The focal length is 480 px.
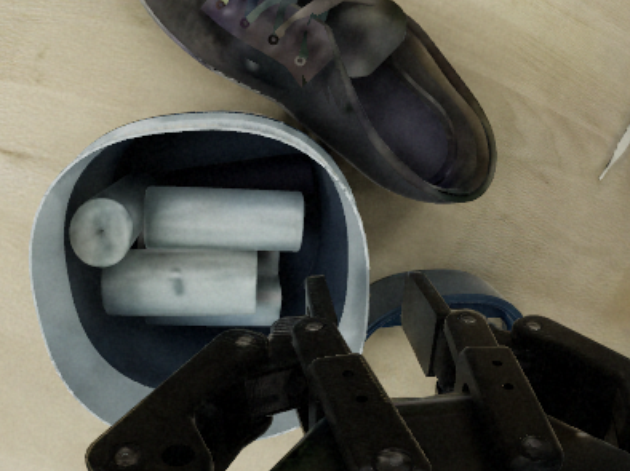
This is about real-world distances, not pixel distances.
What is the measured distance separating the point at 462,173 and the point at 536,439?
0.202 metres

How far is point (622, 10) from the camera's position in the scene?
279 mm

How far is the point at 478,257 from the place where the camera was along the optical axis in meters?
0.317

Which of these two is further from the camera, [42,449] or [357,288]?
[42,449]

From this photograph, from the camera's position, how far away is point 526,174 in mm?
305

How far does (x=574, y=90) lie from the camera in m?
0.292

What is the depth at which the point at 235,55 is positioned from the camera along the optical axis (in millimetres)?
215

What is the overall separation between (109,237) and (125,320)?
0.247 ft

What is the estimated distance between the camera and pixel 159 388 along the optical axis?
96mm

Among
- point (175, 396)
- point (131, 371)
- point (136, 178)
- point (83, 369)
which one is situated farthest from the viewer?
point (136, 178)

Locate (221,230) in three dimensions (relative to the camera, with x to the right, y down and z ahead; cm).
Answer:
(-4.5, -0.2, 23.1)

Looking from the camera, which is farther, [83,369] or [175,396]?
[83,369]

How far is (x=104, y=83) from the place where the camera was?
0.254 m

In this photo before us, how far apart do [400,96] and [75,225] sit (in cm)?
18.1

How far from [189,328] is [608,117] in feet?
1.062

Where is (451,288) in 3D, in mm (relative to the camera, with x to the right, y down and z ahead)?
(82, 31, 283)

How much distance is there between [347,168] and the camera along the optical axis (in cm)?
28.8

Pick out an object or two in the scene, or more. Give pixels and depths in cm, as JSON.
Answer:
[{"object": "light grey ring", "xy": [51, 308], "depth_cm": 17.5}, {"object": "pale cylinder", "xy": [147, 292], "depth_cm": 22.9}, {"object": "grey cylinder", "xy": [123, 214], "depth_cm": 19.5}, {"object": "dark shoe", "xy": [218, 8], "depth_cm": 20.8}]
